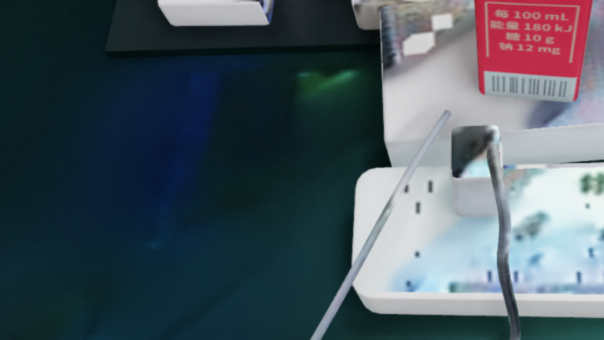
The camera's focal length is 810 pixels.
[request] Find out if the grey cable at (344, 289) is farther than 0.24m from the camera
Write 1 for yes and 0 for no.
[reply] 1
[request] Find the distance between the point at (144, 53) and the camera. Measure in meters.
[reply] around 0.55m
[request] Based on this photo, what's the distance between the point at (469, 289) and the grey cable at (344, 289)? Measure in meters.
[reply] around 0.08m
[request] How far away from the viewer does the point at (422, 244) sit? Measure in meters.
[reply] around 0.42m
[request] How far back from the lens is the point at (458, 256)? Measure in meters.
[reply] around 0.42m
